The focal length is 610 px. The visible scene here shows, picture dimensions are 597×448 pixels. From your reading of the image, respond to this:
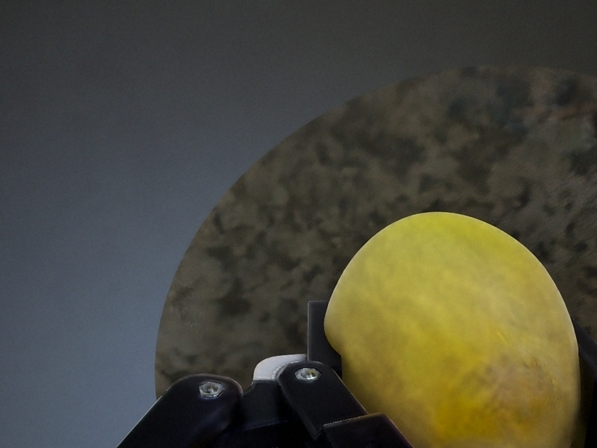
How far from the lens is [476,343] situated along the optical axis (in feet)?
0.385

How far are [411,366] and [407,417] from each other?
1.0 centimetres

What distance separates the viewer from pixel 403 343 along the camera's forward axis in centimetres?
12.1

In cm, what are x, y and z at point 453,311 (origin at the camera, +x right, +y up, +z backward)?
(3.0, -1.7, -12.0)

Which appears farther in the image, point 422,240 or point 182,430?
point 422,240

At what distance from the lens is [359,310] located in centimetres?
13.0

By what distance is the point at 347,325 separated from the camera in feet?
0.432

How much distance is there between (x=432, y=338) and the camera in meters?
0.119

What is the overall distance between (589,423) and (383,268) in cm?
5.4

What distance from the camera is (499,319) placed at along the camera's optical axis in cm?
11.9

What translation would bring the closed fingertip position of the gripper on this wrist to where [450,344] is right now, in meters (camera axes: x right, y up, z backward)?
(-0.007, 0.007, 0.050)

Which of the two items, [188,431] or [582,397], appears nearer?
[188,431]

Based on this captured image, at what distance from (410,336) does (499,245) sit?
0.029 metres

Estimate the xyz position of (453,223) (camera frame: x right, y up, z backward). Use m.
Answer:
(0.034, 0.000, -0.136)

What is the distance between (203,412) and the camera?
0.107m

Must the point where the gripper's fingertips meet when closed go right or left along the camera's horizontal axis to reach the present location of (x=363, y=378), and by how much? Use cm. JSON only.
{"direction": "left", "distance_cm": 2.3}

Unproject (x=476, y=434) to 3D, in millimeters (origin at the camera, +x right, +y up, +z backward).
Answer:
(34, -40, -117)

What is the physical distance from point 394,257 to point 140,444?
0.207ft

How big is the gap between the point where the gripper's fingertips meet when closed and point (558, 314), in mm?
45

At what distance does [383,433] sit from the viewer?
94mm

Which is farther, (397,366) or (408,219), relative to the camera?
(408,219)

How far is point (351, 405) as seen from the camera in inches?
4.27

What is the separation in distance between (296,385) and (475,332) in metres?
0.036

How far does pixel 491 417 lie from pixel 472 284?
0.025 metres
